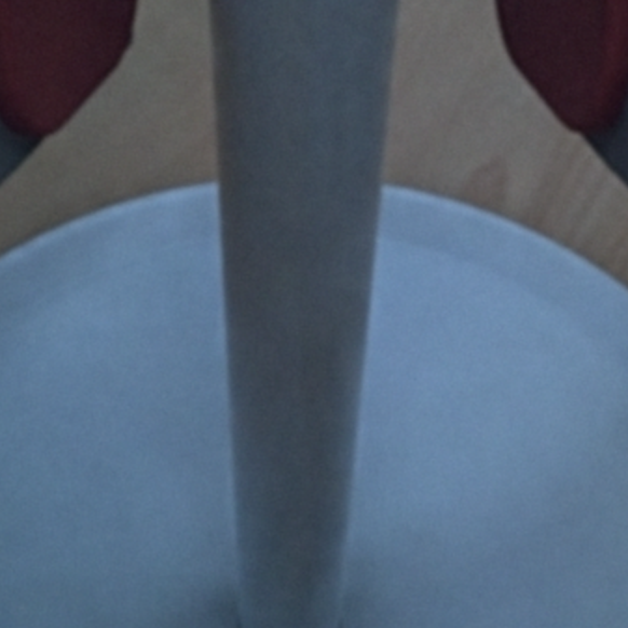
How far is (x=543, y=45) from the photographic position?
0.120 meters

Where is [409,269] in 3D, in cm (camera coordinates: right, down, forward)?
(2.1, -1.0, 31.8)

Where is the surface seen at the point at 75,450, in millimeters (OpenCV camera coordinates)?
(-48, 27, 294)

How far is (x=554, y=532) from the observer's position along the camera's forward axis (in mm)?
284

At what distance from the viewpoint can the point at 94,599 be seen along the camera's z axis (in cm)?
27.7

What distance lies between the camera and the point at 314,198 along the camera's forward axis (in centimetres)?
14.9

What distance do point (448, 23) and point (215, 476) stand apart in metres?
0.146

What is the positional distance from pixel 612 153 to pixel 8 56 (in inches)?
1.89

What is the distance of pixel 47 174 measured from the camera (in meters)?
0.344

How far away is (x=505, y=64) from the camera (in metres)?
0.363

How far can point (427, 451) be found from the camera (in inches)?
11.53

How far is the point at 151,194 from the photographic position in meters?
0.326

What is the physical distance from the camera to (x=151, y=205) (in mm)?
323

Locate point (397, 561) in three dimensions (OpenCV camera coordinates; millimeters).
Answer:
(16, 48, 280)

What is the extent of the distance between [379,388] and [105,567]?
2.60 inches

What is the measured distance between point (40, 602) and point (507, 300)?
0.381ft

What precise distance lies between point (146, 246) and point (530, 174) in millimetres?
95
